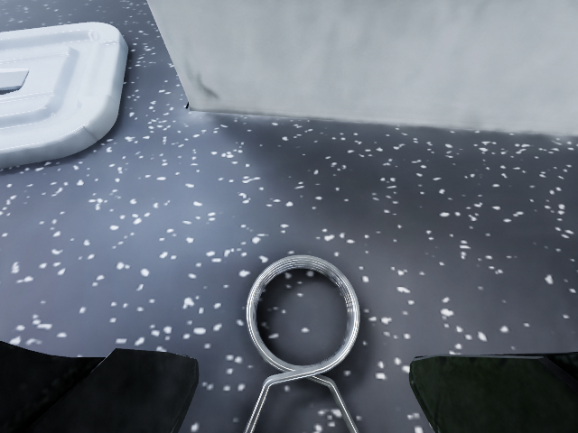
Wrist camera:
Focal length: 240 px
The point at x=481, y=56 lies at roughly 16.0 centimetres from the camera.
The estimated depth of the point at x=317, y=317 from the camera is 13.4 centimetres.
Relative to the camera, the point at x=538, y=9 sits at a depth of 13.7 centimetres.
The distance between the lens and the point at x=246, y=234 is 16.0 centimetres.
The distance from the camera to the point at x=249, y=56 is 17.7 centimetres.
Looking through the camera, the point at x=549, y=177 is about 17.9 centimetres away.
